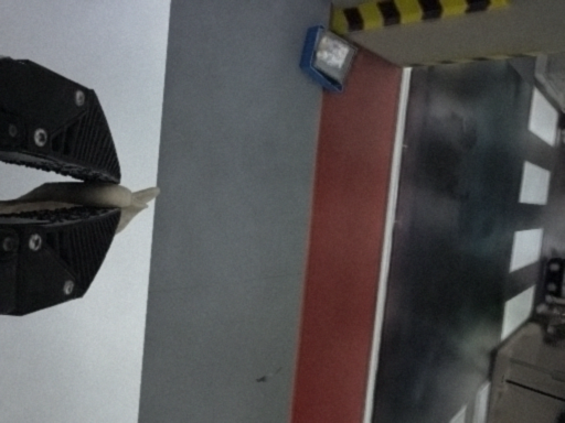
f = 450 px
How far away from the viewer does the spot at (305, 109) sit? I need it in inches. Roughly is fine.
83in

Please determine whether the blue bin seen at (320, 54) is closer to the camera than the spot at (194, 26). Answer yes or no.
no

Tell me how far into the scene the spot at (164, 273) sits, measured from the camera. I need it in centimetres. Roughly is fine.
160cm

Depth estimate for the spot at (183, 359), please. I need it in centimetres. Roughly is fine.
171cm

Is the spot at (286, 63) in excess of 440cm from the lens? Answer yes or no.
no

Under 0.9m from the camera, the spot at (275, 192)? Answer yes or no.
no

